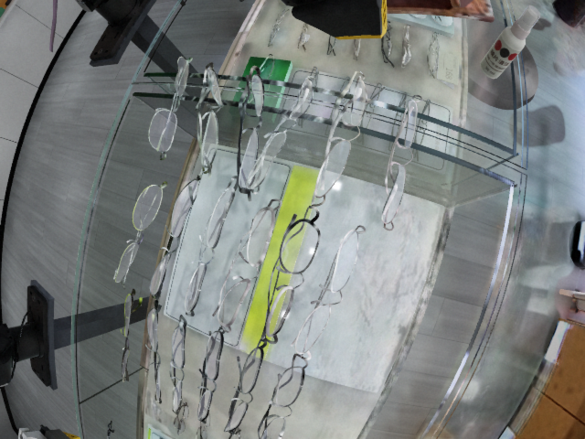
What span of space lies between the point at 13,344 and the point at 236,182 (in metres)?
0.47

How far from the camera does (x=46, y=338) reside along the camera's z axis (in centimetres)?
30.6

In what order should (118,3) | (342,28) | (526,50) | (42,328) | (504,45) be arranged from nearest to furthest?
1. (342,28)
2. (504,45)
3. (118,3)
4. (42,328)
5. (526,50)

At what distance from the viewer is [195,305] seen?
262 millimetres

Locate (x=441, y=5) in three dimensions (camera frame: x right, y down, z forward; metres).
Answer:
(0.200, -0.289, 0.245)

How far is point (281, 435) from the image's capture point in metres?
0.24

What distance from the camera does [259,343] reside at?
0.25 meters

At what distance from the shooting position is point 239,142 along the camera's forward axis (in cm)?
27.1

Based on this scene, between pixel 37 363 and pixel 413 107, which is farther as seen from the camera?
pixel 37 363

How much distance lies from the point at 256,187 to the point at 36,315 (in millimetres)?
469

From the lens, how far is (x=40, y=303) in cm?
30.4

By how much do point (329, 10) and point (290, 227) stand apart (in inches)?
6.71

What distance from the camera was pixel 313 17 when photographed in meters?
0.14

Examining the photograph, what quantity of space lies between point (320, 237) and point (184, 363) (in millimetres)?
208

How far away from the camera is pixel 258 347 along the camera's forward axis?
0.801ft

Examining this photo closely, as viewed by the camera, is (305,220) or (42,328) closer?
(305,220)

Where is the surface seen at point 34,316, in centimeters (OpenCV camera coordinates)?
(-46.7, 17.6, 30.8)
